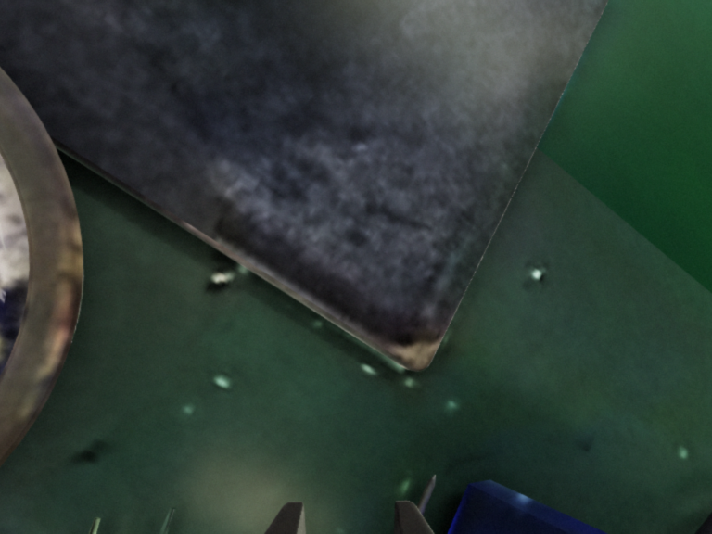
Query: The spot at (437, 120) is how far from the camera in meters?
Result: About 0.179 m
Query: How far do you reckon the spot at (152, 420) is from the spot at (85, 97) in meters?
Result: About 0.080 m
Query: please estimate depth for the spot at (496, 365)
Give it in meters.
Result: About 0.193 m
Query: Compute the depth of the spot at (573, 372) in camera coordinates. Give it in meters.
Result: About 0.207 m
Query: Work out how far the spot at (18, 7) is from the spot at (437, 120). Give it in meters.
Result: About 0.113 m
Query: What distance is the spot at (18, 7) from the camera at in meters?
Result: About 0.133 m
